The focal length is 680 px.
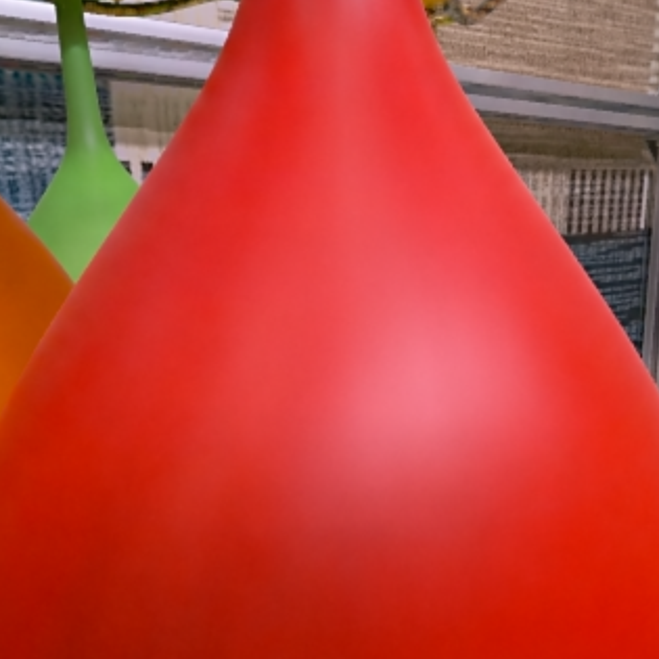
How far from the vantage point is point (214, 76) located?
5.1 cm

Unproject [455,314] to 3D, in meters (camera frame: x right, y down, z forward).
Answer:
(0.007, -0.001, 0.039)

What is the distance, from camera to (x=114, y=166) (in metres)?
0.216

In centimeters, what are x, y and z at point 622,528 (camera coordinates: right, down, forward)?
(1.7, 1.1, 3.8)

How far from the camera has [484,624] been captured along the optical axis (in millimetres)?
33

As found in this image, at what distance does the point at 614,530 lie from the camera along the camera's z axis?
3.7 centimetres

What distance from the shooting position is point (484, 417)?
1.45 inches

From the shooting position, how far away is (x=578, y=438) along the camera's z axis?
0.126 feet

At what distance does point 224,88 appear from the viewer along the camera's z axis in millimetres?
48

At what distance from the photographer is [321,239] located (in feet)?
0.132

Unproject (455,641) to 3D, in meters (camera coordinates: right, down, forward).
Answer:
(0.006, 0.015, 0.032)

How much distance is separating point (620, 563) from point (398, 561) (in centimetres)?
1.3

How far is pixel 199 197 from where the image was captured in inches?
1.73
